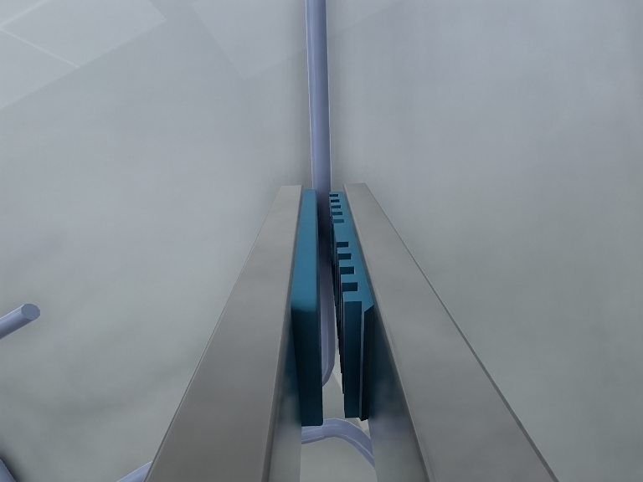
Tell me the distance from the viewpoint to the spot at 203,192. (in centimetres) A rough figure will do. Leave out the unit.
10

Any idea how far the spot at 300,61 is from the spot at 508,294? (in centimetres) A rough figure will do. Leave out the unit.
10

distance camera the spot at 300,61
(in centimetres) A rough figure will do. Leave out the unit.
10

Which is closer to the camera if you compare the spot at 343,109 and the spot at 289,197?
spot at 289,197

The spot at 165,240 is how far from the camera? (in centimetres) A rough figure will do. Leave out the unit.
11

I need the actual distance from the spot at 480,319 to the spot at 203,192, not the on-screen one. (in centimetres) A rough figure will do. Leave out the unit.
10

